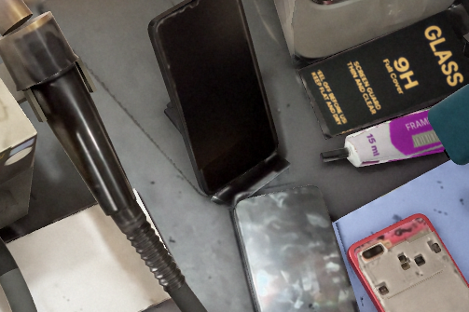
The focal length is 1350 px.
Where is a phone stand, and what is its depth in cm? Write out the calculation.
Position in the image: (269, 169)
Edges: (219, 204), (284, 158)
Size in pixels = sqrt((284 - 219)^2 + (204 - 158)^2) = 80 px
Physical size ≈ 6.3 cm
Depth = focal length * physical size / size in pixels = 1350 * 6.3 / 80 = 106.3 cm
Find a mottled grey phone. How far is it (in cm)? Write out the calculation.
Position in the image: (283, 230)
Edges: (257, 307), (351, 283)
Size in pixels = sqrt((351 - 257)^2 + (307 - 283)^2) = 97 px
Physical size ≈ 7.5 cm
Depth = focal length * physical size / size in pixels = 1350 * 7.5 / 97 = 104.4 cm
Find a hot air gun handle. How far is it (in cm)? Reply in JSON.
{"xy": [26, 58], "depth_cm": 87.1}
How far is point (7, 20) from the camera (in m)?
0.88
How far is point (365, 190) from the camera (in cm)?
105.5
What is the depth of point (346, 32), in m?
1.07
